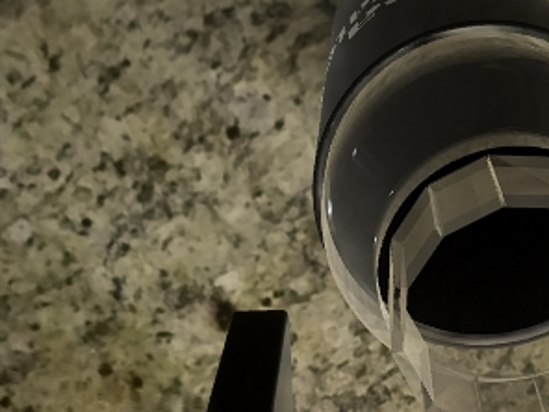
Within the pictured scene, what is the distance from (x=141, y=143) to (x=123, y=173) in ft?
0.042

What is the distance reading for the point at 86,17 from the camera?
0.402m

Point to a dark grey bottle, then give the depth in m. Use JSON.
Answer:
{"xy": [490, 288], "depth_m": 0.279}

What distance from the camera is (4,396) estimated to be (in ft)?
1.477

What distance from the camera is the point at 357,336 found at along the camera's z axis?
0.433m

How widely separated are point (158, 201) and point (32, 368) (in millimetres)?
80

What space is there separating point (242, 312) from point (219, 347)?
285 millimetres

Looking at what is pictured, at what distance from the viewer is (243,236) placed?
16.68 inches

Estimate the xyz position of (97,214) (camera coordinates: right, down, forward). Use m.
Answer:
(-0.061, 0.003, 0.425)

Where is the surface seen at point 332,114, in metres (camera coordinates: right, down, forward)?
(0.012, -0.019, 0.239)

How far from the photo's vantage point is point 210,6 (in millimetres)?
398

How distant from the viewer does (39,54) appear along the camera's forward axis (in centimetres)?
40.7

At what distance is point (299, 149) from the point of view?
412mm

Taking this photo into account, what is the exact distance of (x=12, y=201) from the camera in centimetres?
42.5
